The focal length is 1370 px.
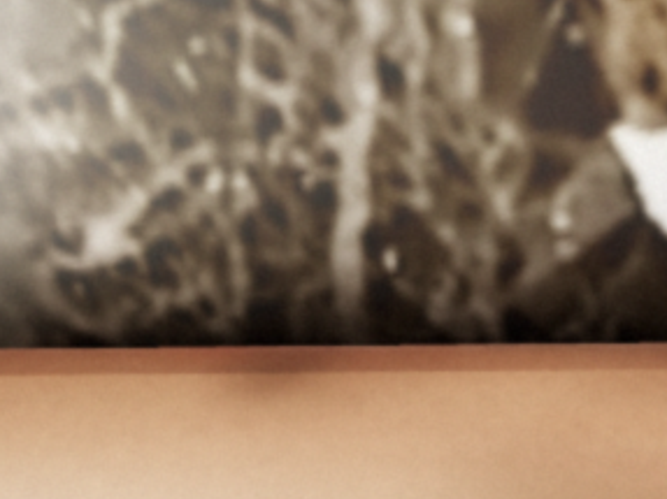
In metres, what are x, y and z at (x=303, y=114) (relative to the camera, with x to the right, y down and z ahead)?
(-0.002, -0.010, 0.096)

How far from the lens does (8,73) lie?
9.6 centimetres

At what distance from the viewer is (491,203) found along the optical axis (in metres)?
0.098

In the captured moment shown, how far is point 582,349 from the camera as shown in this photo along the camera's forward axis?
8.4cm

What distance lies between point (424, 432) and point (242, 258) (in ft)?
0.087

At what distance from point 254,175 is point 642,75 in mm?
28

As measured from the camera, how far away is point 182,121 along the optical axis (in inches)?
3.81

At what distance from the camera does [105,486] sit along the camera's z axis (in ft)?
0.259

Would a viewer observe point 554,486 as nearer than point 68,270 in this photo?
Yes

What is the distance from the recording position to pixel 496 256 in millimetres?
100

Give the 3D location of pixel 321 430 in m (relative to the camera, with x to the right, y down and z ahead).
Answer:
(-0.001, 0.010, 0.080)

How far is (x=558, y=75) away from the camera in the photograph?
0.308ft

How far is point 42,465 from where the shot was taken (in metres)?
0.079

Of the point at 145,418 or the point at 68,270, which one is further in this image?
the point at 68,270

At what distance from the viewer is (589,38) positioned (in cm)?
9.3

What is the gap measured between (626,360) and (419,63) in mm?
26

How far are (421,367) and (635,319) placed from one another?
0.083 ft

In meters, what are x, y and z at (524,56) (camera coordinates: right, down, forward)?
(0.013, -0.013, 0.093)

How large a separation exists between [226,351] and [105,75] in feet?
0.076

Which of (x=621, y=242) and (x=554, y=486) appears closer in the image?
(x=554, y=486)

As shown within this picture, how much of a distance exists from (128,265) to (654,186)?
0.127 ft
